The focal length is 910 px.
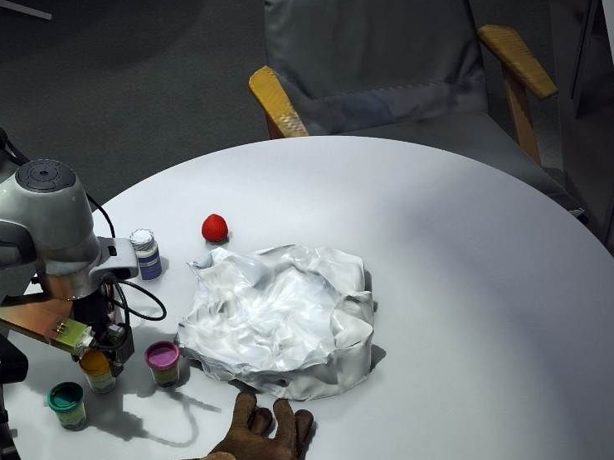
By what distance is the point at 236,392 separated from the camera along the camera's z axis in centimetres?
132.9

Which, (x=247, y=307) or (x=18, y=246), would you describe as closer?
(x=18, y=246)

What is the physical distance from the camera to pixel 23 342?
1.421 m

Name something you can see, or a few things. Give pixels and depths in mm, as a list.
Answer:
- brown plush animal (246, 447): 1190 mm
- white plastic bag (316, 310): 1451 mm
- green modeling dough tub (66, 421): 1270 mm

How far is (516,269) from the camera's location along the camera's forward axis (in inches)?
59.38

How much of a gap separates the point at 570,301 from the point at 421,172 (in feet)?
1.329

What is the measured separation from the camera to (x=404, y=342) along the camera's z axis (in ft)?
4.570

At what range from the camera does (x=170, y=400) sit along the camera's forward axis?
1.321 m

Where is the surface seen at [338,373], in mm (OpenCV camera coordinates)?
(45, 206, 1304)

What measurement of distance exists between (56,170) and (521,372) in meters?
0.722

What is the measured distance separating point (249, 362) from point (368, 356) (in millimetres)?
178

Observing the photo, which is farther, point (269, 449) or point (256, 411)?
point (256, 411)

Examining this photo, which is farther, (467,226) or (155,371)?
(467,226)

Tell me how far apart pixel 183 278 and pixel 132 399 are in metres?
0.261

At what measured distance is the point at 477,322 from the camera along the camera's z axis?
1.419 metres

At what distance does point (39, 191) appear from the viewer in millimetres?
1076

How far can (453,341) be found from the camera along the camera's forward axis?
1.392 metres

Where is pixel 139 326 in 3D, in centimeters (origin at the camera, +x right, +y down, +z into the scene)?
(-26.7, 15.5, 143.9)
